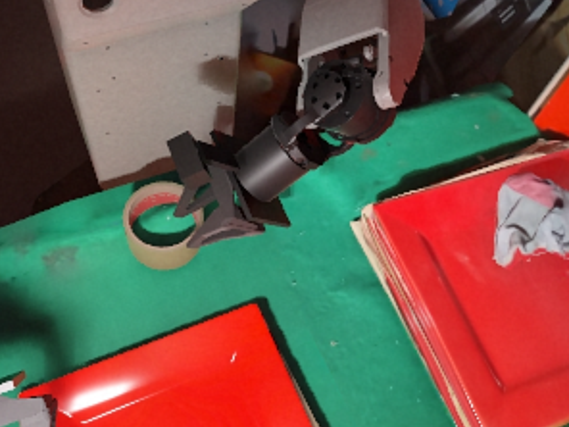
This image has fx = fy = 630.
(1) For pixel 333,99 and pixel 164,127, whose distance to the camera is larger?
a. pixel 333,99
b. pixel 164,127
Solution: b
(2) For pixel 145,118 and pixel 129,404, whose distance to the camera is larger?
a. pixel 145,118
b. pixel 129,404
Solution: a
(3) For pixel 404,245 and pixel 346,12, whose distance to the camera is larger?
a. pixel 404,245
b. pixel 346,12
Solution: a
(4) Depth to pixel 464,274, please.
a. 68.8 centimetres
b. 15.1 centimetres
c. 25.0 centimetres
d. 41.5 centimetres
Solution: a
